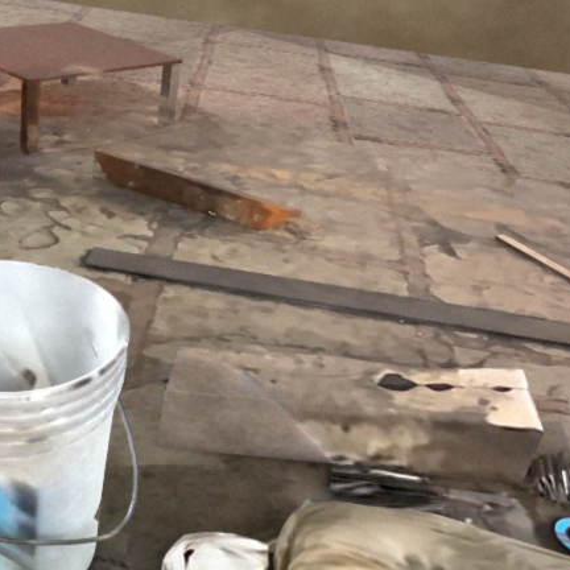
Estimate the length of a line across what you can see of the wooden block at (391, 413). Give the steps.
Real size ≈ 63.9 cm
Edges: (164, 388), (543, 431)
Apparent size = √((543 - 164)² + (431 - 388)²) = 381 px
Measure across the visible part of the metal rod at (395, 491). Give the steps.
Real size ≈ 19.3 cm
Edges: (326, 483), (437, 496)
Apparent size = √((437 - 326)² + (496 - 483)²) = 112 px
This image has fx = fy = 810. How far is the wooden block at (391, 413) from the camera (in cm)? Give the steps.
Depth = focal length × real size / apparent size = 810 × 63.9 / 381 = 135.9 cm
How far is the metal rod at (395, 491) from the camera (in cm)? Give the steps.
Depth = focal length × real size / apparent size = 810 × 19.3 / 112 = 139.6 cm
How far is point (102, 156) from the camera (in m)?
2.392
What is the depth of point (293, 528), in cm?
117.3
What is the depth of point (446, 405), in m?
1.386
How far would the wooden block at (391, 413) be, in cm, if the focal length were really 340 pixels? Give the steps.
Depth = focal length × real size / apparent size = 340 × 63.9 / 381 = 57.0 cm
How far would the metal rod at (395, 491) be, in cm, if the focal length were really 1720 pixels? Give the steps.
Depth = focal length × real size / apparent size = 1720 × 19.3 / 112 = 296.4 cm
